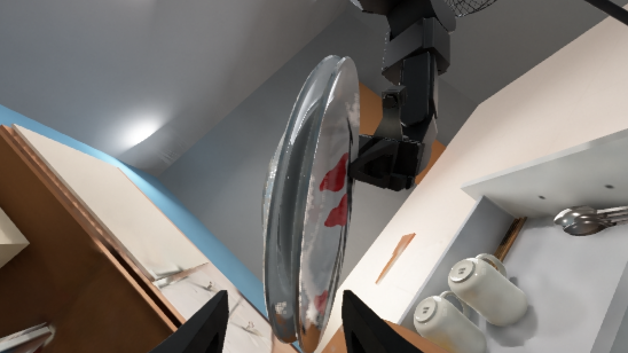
Depth to the white mug seen at (505,299), please. Report lengths in centimetres. A rough figure will do. Number only.

43

Depth to the patterned plate seen at (309,277), please. Report lengths in centimetres. A rough figure will do. Number only.

21

Depth to pixel (478,303), please. Report lengths in centimetres. A rough figure will do. Number only.

44

Depth to pixel (512,218), please. Report lengths in centimetres. A rough figure will do. Number only.

60

Depth to the steel spoon seen at (588,216), please. Report lengths in centimetres. A rough figure will do. Number only.

44

Depth to pixel (558,232), please. Report lengths in centimetres. A rough figure will do. Number only.

49

Need depth of pixel (392,78) from the camera. Report lengths in centimetres. A rough figure will do. Number only.

51

